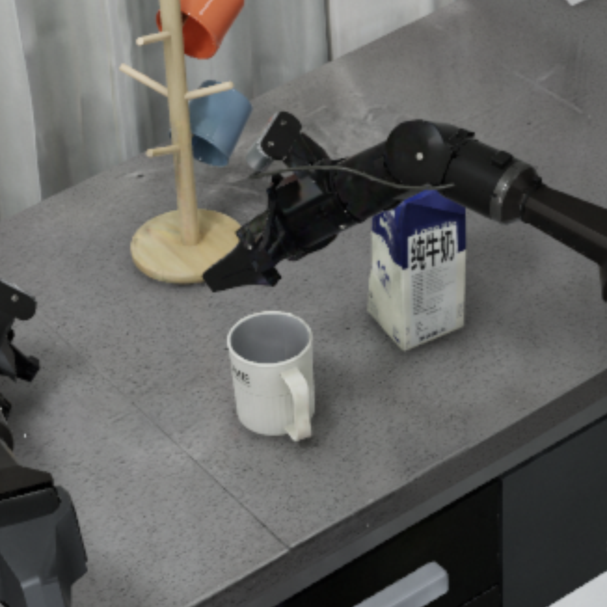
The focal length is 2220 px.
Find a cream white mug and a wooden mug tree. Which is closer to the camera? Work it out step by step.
Cream white mug: pixel (261, 408), depth ≈ 217.6 cm
Wooden mug tree: pixel (190, 252), depth ≈ 242.4 cm
Compare the depths: 217.6 < 242.4
Closer to the camera: cream white mug
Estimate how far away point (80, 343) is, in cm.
235.2
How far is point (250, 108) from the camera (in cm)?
239.7
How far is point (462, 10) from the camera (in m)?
2.768
